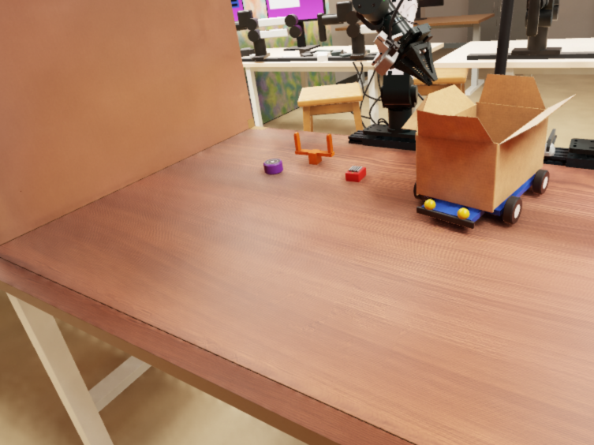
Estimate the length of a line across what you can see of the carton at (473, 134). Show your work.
Actual size: about 27.8 cm
Opposite edges: (418, 108), (542, 166)
Size in the image = sqrt((542 - 418)^2 + (166 - 108)^2) = 137 px
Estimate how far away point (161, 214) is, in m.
0.913
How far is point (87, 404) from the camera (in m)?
1.023
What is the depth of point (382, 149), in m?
1.145
